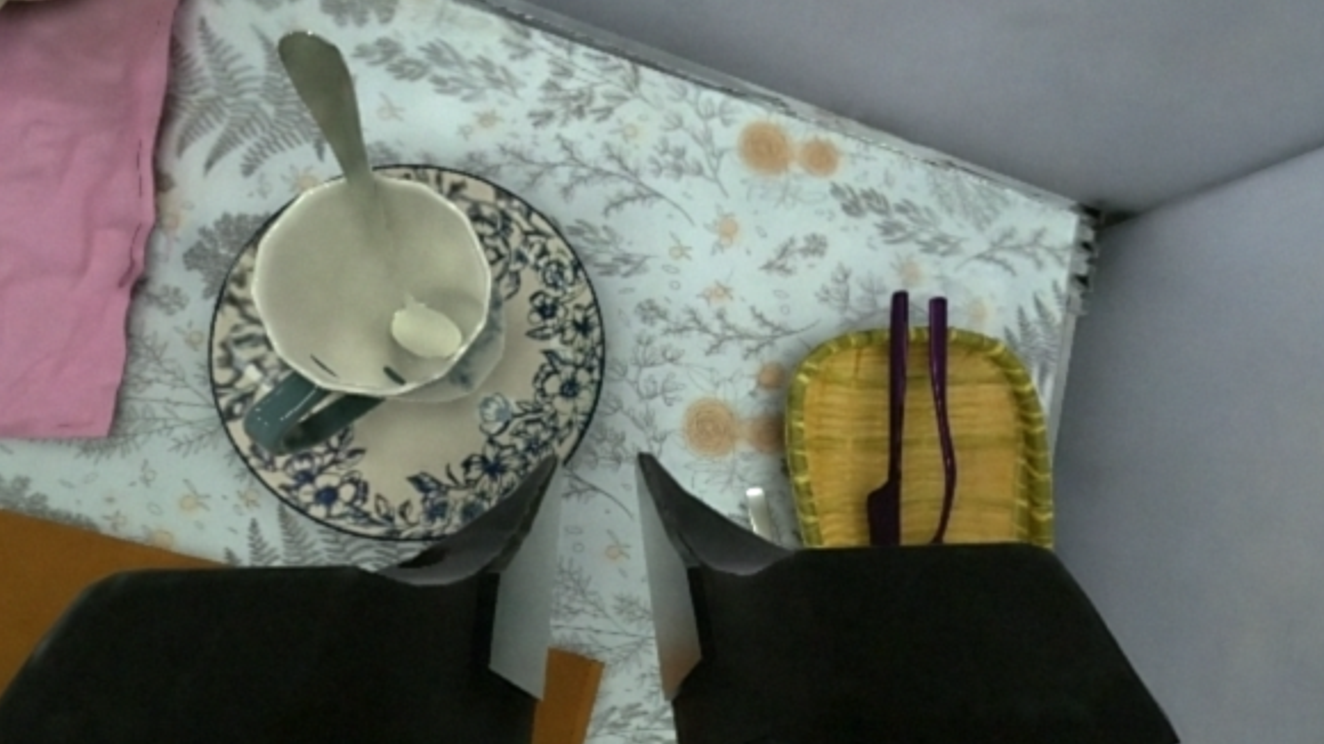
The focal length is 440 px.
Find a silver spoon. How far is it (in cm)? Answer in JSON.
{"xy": [325, 101], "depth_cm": 13.9}
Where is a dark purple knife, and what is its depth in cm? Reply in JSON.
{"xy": [884, 528], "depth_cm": 28.1}
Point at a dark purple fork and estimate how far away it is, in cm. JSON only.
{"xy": [950, 464], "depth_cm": 27.2}
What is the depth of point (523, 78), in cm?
29.9
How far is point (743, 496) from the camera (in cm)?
29.5
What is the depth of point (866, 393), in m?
0.302
